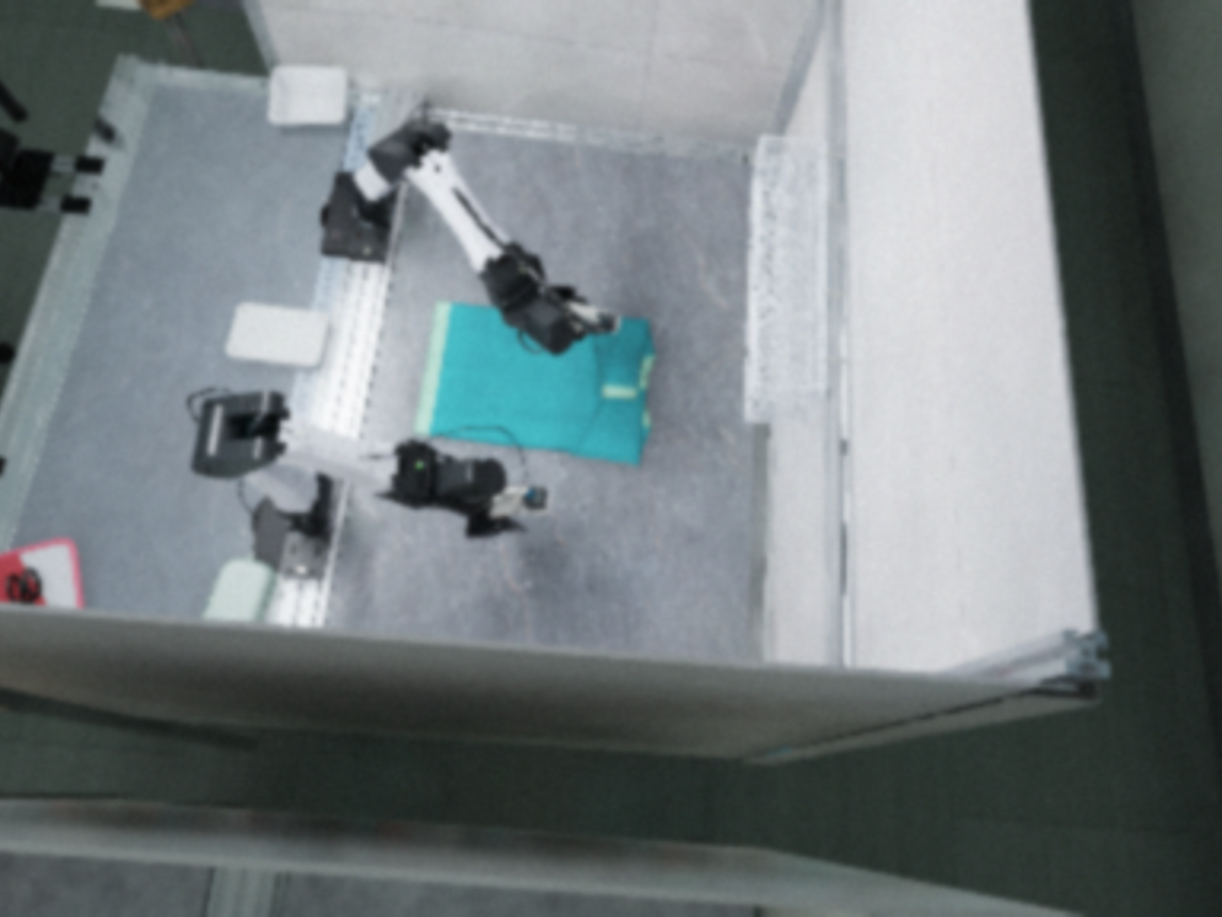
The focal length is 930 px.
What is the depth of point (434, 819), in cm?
212.6
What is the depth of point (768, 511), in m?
1.669
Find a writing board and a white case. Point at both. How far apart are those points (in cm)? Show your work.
Writing board: pixel (58, 571), depth: about 149.1 cm
White case: pixel (262, 345), depth: about 164.3 cm
Offset in the image plane: about 46.4 cm
Depth offset = 164.3 - 149.1 = 15.2 cm
Distance = sqrt(offset in the image plane^2 + depth offset^2) = sqrt(46.4^2 + 15.2^2) = 48.8 cm
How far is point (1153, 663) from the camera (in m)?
2.402
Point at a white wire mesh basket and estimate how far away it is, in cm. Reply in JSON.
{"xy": [822, 269], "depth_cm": 135.8}
